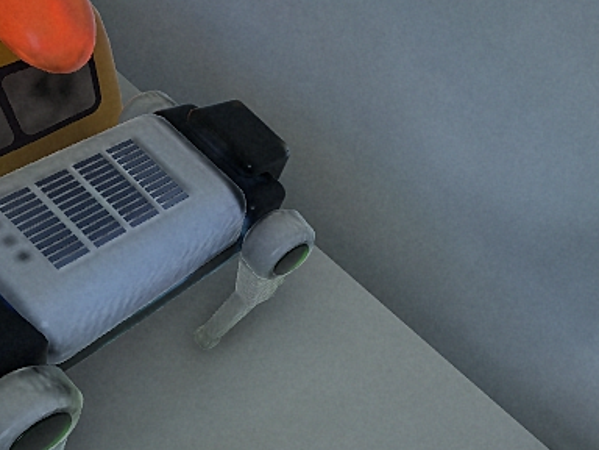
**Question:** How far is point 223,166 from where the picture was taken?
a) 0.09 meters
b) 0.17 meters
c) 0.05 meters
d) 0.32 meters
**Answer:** b

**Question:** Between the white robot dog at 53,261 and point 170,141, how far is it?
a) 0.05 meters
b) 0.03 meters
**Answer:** a

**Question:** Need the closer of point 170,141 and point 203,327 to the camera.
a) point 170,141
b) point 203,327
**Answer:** a

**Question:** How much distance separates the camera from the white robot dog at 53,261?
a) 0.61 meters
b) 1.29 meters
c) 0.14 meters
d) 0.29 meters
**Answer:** c

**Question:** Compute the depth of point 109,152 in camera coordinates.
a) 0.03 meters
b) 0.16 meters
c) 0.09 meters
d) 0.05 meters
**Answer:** b

